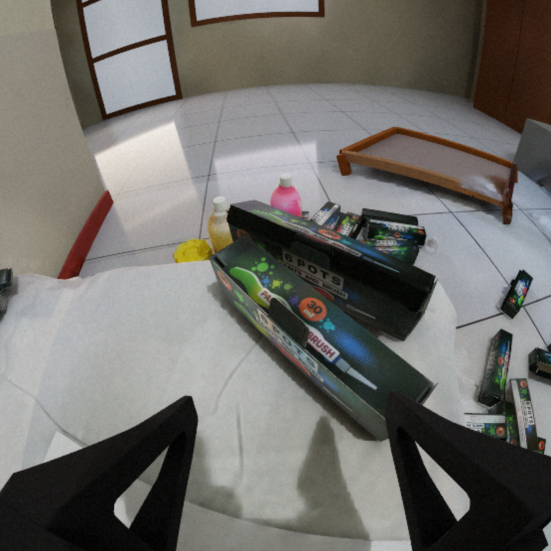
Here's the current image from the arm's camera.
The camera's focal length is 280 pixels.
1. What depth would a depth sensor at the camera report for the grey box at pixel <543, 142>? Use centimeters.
Roughly 83.3 centimetres.
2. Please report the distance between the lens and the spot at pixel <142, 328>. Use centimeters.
Roughly 20.7 centimetres.
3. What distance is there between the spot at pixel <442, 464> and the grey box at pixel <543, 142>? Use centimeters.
Roughly 166.9 centimetres.
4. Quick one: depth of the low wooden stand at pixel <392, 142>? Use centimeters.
Roughly 105.2 centimetres.
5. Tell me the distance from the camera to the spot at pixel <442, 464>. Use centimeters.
Roughly 5.3 centimetres.
